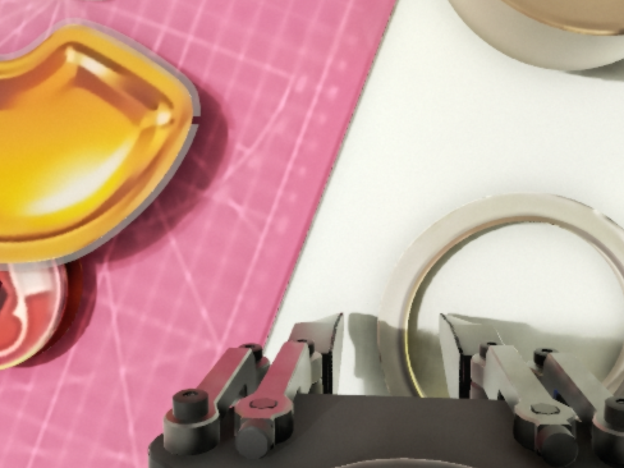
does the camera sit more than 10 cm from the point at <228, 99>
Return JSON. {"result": true}
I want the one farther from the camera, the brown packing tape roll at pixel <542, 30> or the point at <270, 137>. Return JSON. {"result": "point at <270, 137>"}
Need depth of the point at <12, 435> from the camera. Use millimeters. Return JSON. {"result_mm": 257}
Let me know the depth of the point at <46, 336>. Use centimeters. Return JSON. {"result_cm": 24}
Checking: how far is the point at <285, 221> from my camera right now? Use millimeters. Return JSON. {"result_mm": 244}
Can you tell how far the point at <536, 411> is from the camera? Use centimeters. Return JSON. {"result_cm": 12}
